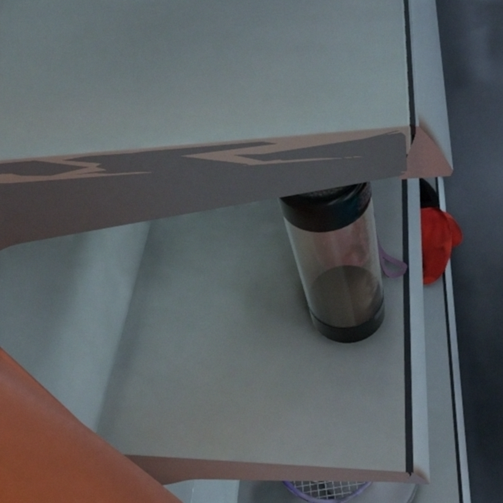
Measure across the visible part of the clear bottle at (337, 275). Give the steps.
Real size ~ 6.9 cm
Endpoints: (302, 283), (379, 266)
Size in pixels = sqrt((379 - 302)**2 + (283 - 266)**2) = 79 px
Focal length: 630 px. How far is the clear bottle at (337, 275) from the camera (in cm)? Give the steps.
Depth = focal length * real size / size in pixels = 630 * 6.9 / 79 = 55.0 cm
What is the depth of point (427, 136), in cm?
24.5
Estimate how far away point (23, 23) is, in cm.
35.9
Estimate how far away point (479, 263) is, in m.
1.433
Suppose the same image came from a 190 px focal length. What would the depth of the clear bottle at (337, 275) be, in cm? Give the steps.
Depth = focal length * real size / size in pixels = 190 * 6.9 / 79 = 16.6 cm
